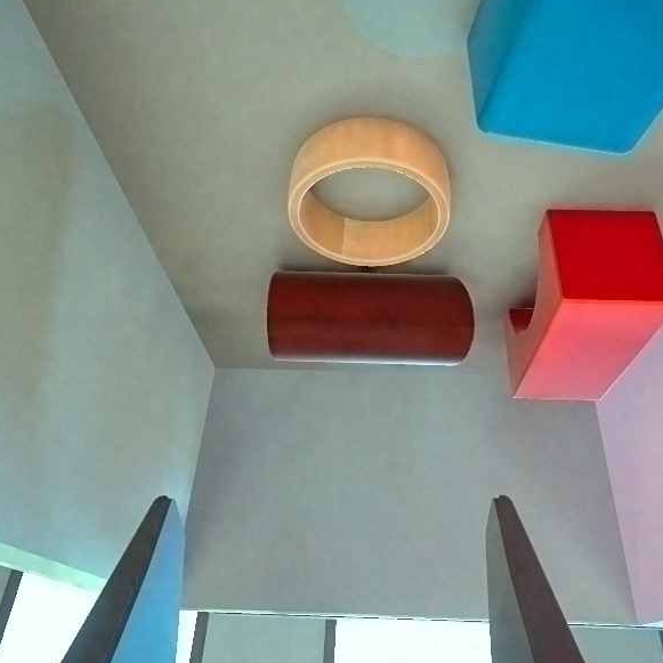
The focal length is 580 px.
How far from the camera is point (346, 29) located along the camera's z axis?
4.41 inches

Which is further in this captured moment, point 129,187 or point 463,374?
point 463,374

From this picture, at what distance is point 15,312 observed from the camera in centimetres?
11.6

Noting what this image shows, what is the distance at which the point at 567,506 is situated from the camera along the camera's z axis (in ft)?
0.698

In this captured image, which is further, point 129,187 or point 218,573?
point 218,573

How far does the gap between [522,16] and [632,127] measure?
29mm

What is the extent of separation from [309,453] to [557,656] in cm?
15.9

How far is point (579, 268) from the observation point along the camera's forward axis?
0.459 feet

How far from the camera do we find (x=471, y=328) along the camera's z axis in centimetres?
16.4

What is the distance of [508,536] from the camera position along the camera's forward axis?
0.295 feet

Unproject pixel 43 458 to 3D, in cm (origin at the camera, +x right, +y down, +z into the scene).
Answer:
(-6.1, 2.7, 12.8)

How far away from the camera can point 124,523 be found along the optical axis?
16.9 centimetres

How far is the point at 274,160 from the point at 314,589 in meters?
0.146

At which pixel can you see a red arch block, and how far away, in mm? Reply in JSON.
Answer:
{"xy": [584, 339], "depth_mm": 151}

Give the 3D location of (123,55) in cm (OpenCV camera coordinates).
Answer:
(-4.4, -5.8, 12.2)

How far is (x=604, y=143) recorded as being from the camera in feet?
0.314

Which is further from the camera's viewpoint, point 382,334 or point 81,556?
point 382,334

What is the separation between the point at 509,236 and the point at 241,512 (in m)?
0.140

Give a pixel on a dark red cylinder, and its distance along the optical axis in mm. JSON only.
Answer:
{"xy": [346, 323], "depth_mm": 167}

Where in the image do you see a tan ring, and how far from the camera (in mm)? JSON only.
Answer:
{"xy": [324, 234], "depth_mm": 153}
